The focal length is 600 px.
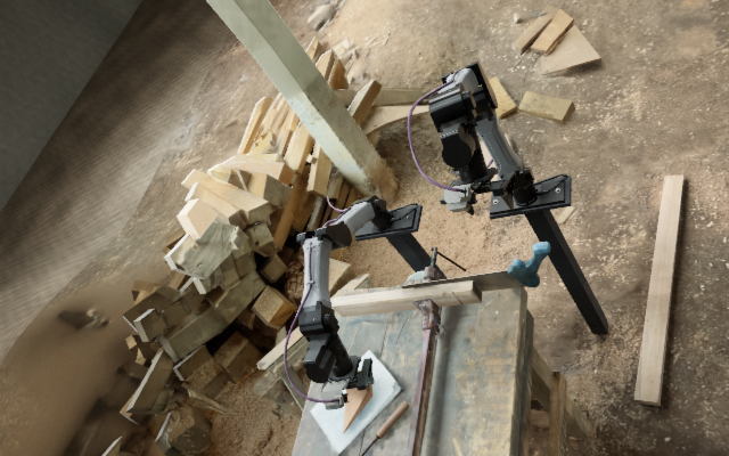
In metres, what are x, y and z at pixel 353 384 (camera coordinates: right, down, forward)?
(-0.027, 0.386, 1.476)

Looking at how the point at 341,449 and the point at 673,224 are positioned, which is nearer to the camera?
the point at 341,449

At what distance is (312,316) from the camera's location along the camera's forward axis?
56.07 inches

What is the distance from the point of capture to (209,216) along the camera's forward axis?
1950mm

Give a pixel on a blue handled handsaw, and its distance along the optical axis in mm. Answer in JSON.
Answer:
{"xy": [494, 281], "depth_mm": 1453}

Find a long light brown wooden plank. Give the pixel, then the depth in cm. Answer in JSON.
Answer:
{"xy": [458, 296], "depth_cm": 149.0}

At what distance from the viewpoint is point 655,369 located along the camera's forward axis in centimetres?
200.0

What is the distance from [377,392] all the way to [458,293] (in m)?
0.345

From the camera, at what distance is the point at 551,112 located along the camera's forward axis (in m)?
2.899

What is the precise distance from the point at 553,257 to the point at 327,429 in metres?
0.848

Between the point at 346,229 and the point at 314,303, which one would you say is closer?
the point at 314,303

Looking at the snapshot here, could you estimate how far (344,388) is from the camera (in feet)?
4.755

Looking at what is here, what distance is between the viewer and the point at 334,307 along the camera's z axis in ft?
5.457

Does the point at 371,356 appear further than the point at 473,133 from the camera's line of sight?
Yes

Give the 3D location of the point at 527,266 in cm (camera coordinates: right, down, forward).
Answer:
(37.2, 8.7, 136.5)

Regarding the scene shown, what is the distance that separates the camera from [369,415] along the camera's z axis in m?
1.538

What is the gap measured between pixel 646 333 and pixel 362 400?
1.133m

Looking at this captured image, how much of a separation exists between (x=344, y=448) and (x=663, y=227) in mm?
1546

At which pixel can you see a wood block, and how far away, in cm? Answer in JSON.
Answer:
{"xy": [198, 210], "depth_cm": 191.8}

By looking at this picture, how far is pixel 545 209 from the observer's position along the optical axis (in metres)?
1.626
